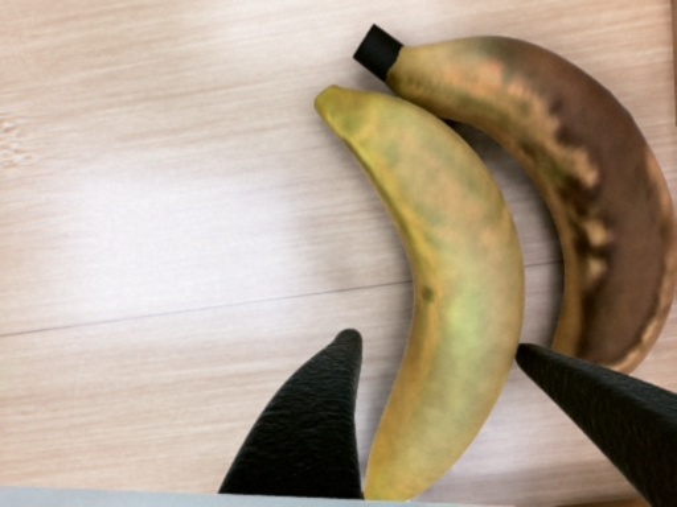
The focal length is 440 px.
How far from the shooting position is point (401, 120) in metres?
0.14

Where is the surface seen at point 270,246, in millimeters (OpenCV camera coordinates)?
(-28, -3, 180)

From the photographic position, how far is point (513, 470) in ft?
0.62

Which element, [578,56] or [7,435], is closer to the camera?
[578,56]

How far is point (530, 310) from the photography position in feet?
0.59

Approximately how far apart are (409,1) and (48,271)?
0.18 meters

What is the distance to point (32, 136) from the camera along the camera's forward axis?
178 mm

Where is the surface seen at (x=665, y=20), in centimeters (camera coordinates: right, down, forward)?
(12.0, -8.5, 16.2)

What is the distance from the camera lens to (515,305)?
5.62 inches

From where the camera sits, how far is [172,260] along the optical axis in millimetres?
183

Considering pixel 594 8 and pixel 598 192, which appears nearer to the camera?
pixel 598 192

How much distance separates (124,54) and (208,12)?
37mm

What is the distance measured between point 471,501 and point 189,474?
0.12 meters

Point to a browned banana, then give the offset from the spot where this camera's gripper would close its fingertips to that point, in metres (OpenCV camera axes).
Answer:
[608, 234], offset (0.051, -0.039, -0.023)

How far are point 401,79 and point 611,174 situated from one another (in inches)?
2.88

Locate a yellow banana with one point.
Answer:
(459,338)

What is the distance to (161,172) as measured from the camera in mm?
178

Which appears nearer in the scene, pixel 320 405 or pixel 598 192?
pixel 320 405

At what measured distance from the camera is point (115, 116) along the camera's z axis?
0.576 ft
